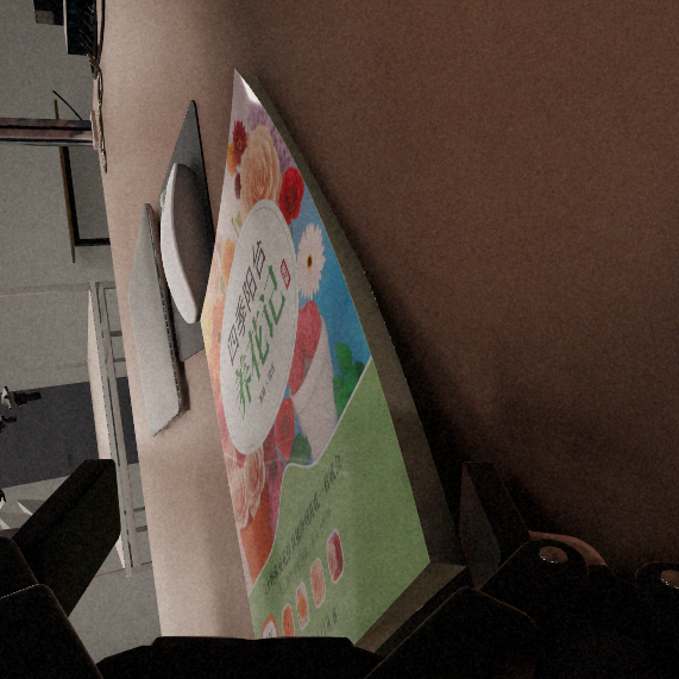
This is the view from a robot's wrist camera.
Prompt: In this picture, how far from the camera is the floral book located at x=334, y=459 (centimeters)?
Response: 19.6 centimeters.

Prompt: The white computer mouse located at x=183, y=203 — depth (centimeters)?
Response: 40.1 centimeters.

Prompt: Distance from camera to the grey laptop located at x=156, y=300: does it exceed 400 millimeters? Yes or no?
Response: Yes.

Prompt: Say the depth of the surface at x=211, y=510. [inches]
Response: 20.7 inches.

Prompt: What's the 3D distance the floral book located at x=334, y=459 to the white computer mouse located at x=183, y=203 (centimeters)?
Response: 26.3 centimeters.

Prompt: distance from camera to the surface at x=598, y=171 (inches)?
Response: 4.4 inches.

